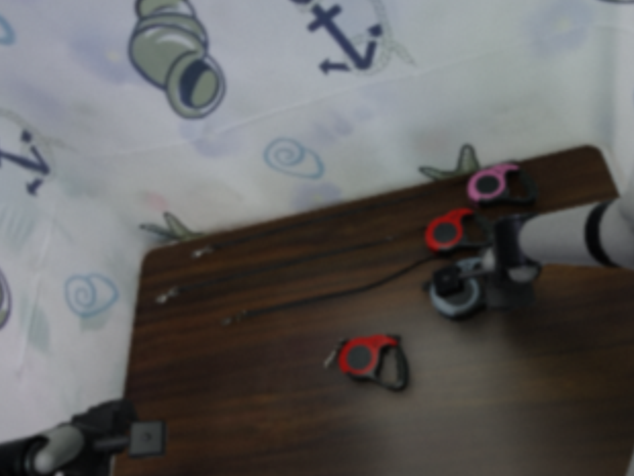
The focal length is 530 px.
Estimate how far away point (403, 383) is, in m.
0.87
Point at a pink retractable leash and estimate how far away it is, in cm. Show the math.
Position in the image: (487, 184)
Endpoints: (468, 185), (537, 185)
Size in the image = 537 − 468 = 69 px
True size ≈ 12.4 cm
Depth = focal length × true size / size in the image = 530 × 12.4 / 69 = 95.2 cm
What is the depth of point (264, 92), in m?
0.89
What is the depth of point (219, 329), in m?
1.06
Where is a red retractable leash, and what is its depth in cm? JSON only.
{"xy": [440, 229], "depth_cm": 98.2}
